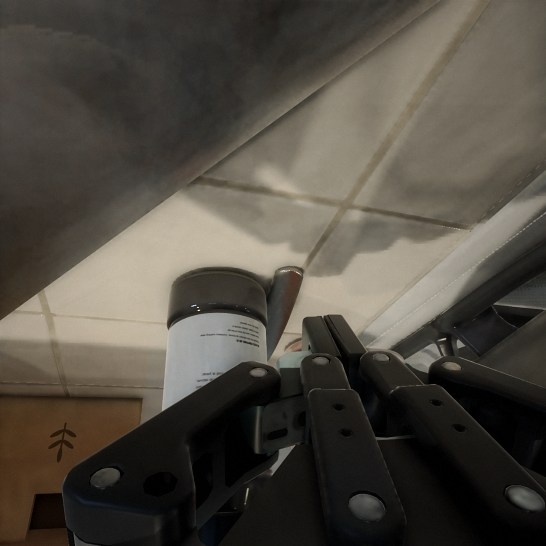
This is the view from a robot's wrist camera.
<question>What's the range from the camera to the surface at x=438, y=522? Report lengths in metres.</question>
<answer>0.071</answer>
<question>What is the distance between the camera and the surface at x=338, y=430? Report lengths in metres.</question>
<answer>0.084</answer>
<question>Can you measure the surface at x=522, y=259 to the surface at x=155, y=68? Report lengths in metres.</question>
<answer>0.195</answer>
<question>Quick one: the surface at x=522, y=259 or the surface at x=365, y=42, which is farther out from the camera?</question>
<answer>surface at x=522, y=259</answer>
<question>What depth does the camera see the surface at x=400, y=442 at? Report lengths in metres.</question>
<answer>0.092</answer>
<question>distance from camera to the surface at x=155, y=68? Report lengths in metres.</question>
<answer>0.081</answer>
